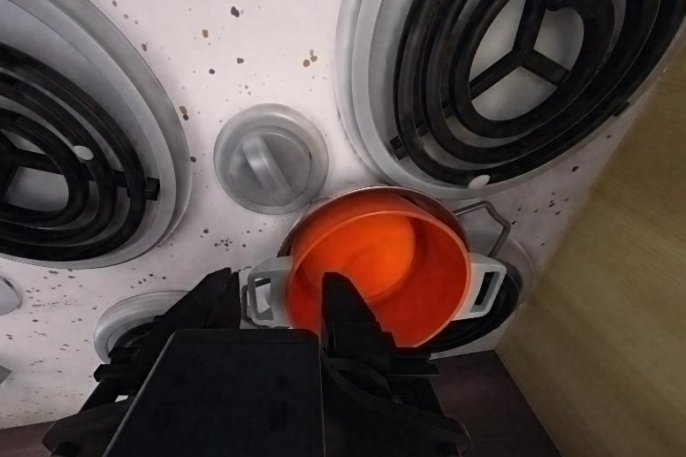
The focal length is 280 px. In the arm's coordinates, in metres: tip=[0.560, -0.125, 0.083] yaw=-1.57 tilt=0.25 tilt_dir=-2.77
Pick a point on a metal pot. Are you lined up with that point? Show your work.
Metal pot: pixel (436, 206)
Spot straight below the gripper: (278, 273)
Error right in the picture ≈ 0.071 m
Error up in the picture ≈ 0.027 m
Picture right, in the arm's axes = (cos(yaw), sin(yaw)) = (cos(-1.57), sin(-1.57)) = (0.001, -1.000)
Picture up, in the arm's axes = (-sin(yaw), cos(yaw)) = (1.000, 0.001)
Move = error right × picture right + error up × picture up = 0.071 × (0.001, -1.000) + 0.027 × (1.000, 0.001) = (0.027, -0.071) m
Target = tip + move = (0.560, -0.125) + (0.027, -0.071) = (0.587, -0.196) m
Distance to move = √(0.027² + (-0.071)²) = 0.076 m
Lined up (within 0.02 m)? 0.076 ≥ 0.02, so no
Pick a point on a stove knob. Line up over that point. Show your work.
Stove knob: pixel (278, 172)
Spot straight below the gripper: (278, 273)
Error right in the picture ≈ 0.003 m
Error up in the picture ≈ 0.040 m
Picture right, in the arm's axes = (cos(yaw), sin(yaw)) = (cos(-1.57), sin(-1.57)) = (0.001, -1.000)
Picture up, in the arm's axes = (-sin(yaw), cos(yaw)) = (1.000, 0.001)
Move = error right × picture right + error up × picture up = 0.003 × (0.001, -1.000) + 0.040 × (1.000, 0.001) = (0.040, -0.003) m
Target = tip + move = (0.560, -0.125) + (0.040, -0.003) = (0.600, -0.128) m
Distance to move = √(0.040² + (-0.003)²) = 0.040 m
Lined up before the move (within 0.02 m)? 0.040 ≥ 0.02, so no
